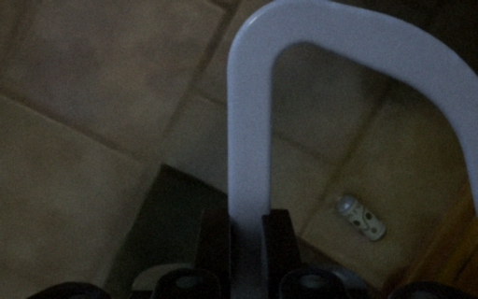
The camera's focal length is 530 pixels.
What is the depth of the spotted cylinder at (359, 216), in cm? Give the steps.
Real size ~ 9.8 cm
Edges: (340, 200), (382, 235)
Apparent size = sqrt((382 - 340)**2 + (235 - 200)**2) = 55 px
Depth = focal length * real size / apparent size = 530 * 9.8 / 55 = 94.4 cm
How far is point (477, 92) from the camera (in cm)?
12.4
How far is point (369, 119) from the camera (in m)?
0.951
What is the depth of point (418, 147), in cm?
96.5
